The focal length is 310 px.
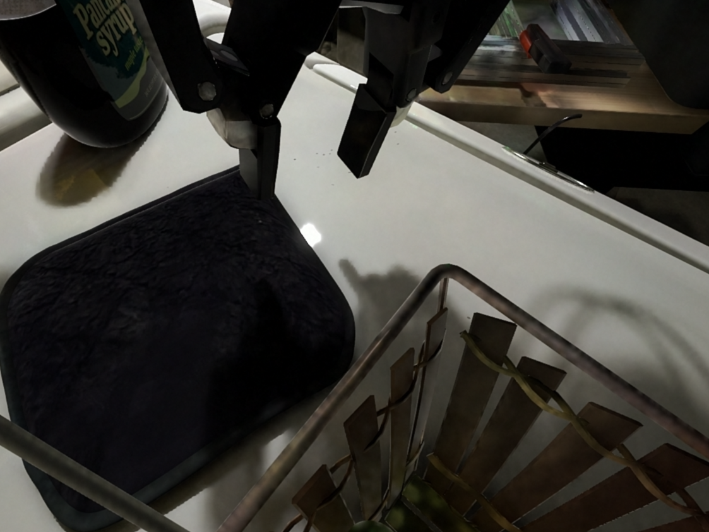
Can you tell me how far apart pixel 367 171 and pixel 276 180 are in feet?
0.30

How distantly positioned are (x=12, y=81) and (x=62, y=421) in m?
0.27

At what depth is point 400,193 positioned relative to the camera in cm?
23.1

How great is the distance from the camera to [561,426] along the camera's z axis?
0.17m

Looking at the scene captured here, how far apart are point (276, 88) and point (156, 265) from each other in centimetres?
12.1

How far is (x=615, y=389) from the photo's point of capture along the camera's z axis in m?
0.08

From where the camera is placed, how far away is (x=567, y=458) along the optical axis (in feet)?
0.32

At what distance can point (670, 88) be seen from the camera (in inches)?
17.53

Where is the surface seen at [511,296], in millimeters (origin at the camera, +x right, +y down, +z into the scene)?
(97, 19, 201)

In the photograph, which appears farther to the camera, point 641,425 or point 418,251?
point 418,251

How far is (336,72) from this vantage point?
32.4 cm

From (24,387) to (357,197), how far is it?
0.684ft

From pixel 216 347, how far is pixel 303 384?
4.6 centimetres

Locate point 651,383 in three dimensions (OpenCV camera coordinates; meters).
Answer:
(0.166, 0.066, 0.184)

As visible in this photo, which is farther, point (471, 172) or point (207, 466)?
point (471, 172)

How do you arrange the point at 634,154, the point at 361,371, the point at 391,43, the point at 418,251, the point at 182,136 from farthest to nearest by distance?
the point at 634,154 > the point at 182,136 > the point at 418,251 > the point at 391,43 > the point at 361,371

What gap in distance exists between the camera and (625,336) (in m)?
0.20

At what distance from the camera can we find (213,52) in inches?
3.32

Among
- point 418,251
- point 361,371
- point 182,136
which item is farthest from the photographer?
point 182,136

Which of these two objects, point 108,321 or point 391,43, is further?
point 108,321

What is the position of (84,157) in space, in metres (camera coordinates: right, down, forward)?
(-0.195, -0.078, 0.212)

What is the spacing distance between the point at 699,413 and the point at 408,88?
0.23 meters

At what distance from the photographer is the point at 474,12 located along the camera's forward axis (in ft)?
0.40
